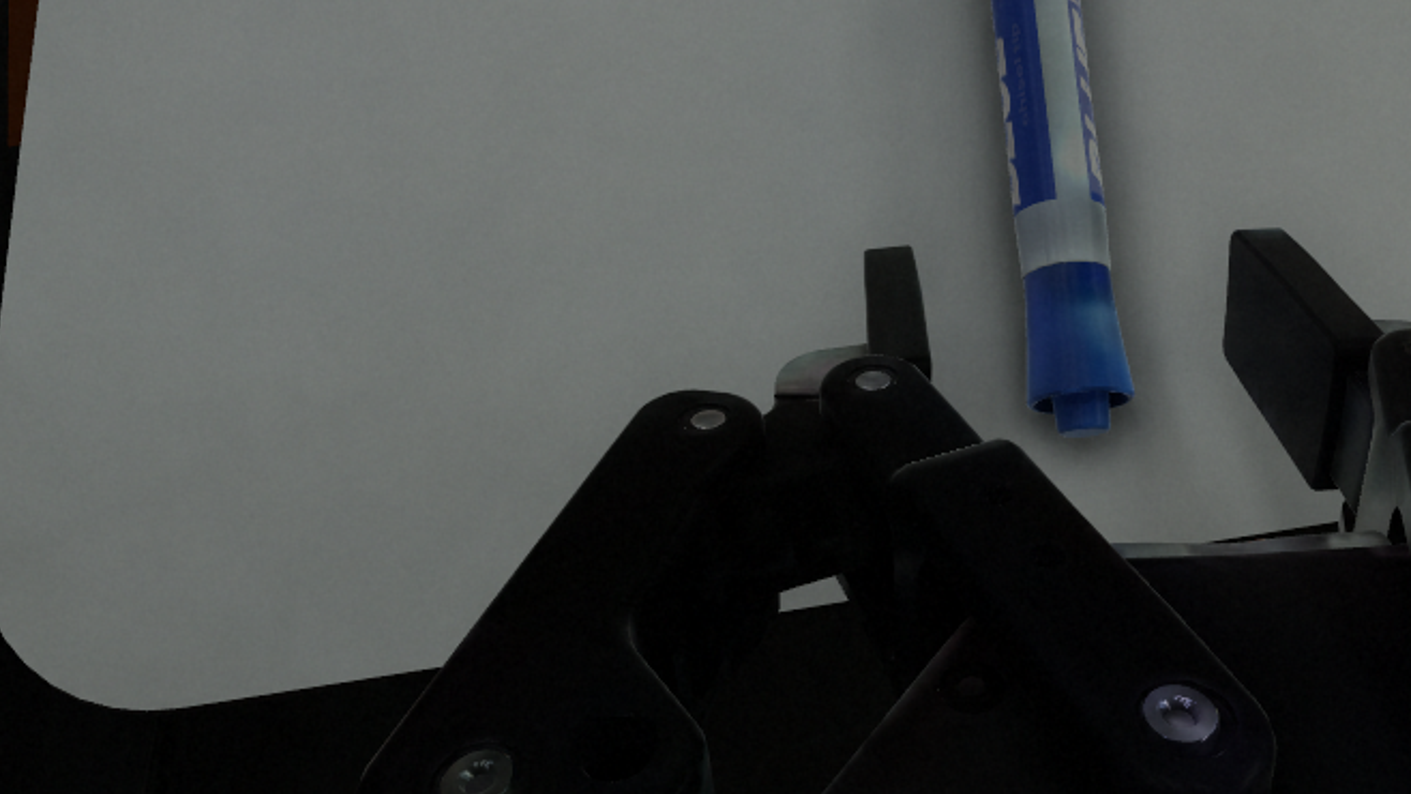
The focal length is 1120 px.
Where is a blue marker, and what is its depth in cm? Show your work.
Location: (1053, 18)
Endpoints: (997, 60), (1084, 50)
Size in pixels = √((1084 - 997)² + (60 - 50)²) = 88 px
Actual size ≈ 1.7 cm
Distance = focal length · actual size / size in pixels = 1120 · 1.7 / 88 = 21.6 cm
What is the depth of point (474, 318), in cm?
21.6
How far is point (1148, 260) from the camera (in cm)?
21.7
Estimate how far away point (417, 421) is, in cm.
21.0
